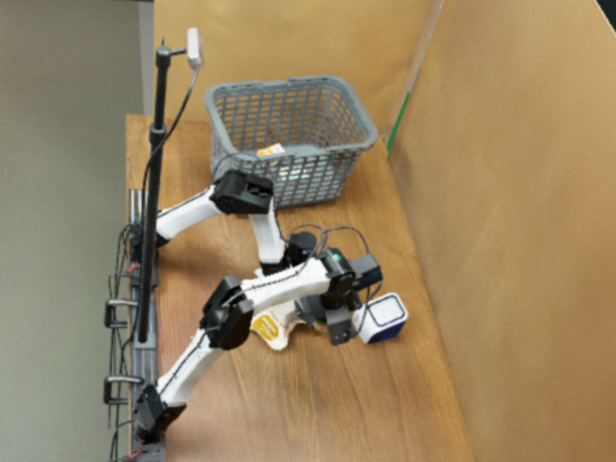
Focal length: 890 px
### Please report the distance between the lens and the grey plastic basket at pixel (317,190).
2.49 m

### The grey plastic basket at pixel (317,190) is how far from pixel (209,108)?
0.39 m

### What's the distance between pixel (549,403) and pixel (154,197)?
0.89 m

